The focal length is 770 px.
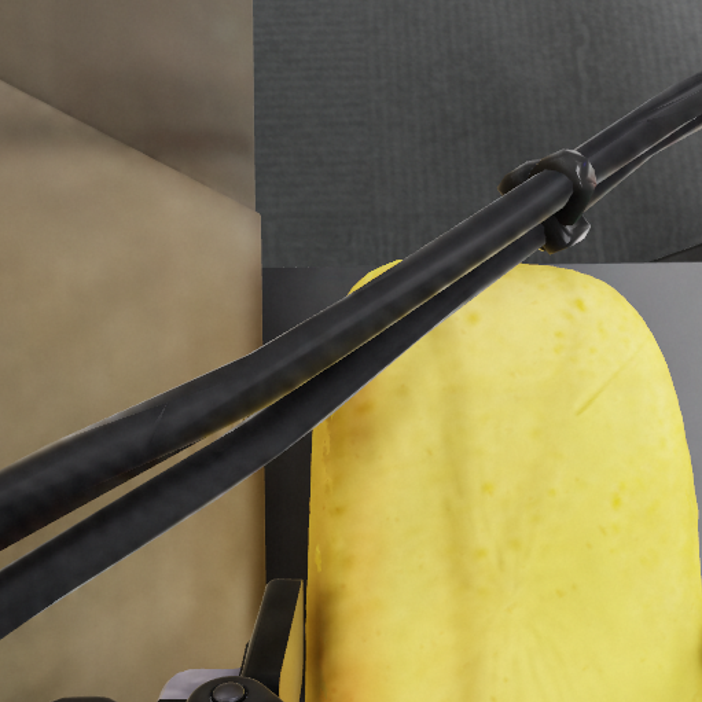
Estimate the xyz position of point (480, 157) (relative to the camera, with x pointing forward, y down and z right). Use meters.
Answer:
(1.071, -0.269, 0.180)

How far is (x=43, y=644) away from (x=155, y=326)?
68 mm

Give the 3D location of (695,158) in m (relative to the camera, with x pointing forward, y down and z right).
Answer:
(1.068, -0.268, 0.481)

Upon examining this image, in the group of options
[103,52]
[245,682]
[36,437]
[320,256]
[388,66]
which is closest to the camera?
[245,682]

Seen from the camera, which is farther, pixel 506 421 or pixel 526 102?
pixel 526 102

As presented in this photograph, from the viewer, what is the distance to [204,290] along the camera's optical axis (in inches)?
7.28

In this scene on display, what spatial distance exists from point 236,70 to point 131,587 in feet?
0.46

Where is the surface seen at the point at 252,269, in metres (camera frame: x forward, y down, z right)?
(0.202, -0.021, -0.026)

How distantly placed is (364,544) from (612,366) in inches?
2.43

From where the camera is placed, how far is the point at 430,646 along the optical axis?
5.66 inches

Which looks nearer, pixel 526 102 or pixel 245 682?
pixel 245 682

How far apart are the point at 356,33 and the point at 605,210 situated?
0.44 metres

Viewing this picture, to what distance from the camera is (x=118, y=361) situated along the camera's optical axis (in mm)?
159

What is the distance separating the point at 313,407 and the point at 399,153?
1.04 m

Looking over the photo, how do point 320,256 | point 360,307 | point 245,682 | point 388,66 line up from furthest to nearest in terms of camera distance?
point 388,66, point 320,256, point 245,682, point 360,307

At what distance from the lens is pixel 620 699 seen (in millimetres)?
138

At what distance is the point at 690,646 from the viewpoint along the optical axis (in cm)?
14.3

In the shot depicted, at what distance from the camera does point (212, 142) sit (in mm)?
201

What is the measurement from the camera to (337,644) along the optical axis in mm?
149

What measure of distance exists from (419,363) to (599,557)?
0.05 m

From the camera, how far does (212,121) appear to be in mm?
203

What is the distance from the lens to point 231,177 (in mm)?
205

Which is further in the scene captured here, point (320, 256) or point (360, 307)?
point (320, 256)
